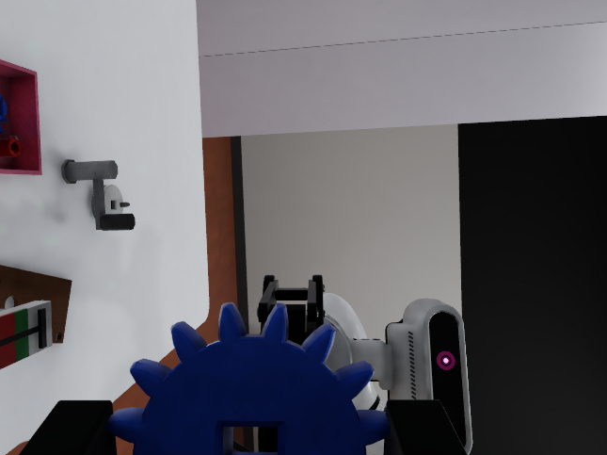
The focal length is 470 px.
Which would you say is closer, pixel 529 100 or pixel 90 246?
pixel 90 246

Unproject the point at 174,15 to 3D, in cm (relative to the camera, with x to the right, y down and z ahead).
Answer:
(-18.0, -29.6, 63.7)

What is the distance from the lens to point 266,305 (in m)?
0.149

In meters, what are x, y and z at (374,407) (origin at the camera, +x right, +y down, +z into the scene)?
(0.062, 0.159, 0.432)

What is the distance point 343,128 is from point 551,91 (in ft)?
2.139

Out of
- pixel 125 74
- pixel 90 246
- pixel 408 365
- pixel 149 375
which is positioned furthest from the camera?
pixel 125 74

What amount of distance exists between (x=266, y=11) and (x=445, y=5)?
39.4 centimetres

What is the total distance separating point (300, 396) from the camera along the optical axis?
0.257 ft

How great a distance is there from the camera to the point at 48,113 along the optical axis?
14.82 inches

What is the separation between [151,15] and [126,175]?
0.216 meters

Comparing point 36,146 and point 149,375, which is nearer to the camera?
point 149,375

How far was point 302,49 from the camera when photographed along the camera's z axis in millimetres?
1309

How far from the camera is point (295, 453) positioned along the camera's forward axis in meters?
0.077

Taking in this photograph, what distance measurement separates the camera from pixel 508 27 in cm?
121.3

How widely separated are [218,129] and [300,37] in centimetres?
57.9

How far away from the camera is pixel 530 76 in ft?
4.573

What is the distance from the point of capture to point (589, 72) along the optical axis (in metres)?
1.371
